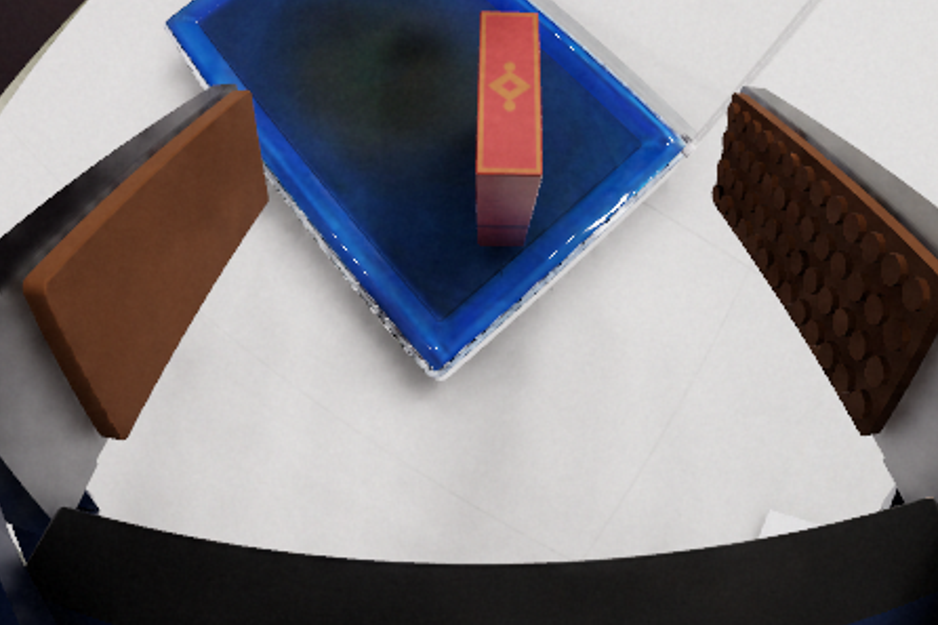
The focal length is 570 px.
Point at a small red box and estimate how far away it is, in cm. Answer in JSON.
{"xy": [495, 146], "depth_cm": 8.8}
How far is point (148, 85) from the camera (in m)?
0.16
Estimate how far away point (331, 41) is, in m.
0.14
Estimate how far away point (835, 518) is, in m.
0.13
